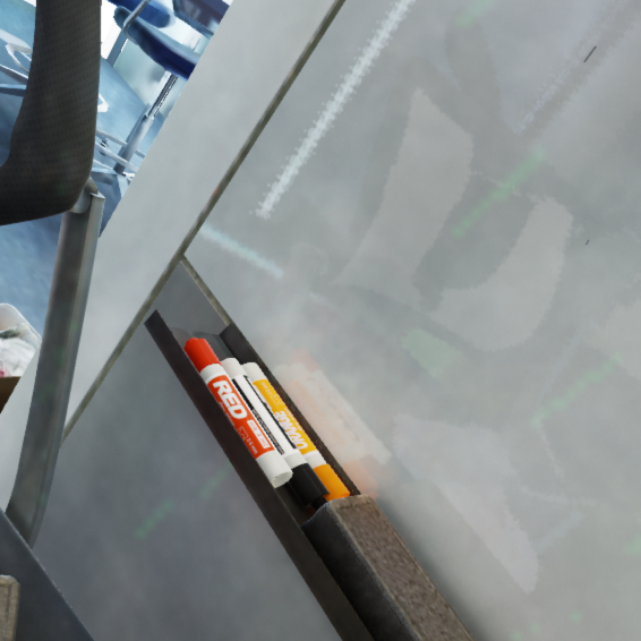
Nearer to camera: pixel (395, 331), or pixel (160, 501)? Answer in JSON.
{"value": "pixel (395, 331)"}
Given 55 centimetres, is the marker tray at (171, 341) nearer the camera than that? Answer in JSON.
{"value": true}
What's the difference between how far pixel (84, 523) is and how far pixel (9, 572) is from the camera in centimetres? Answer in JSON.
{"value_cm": 21.1}
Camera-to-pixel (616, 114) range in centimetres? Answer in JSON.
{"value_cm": 33.4}
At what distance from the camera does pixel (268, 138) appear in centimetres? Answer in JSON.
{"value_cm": 47.8}
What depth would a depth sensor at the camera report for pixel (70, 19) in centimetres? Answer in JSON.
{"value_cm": 34.0}
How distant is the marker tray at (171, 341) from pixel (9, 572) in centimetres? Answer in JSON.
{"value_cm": 17.7}
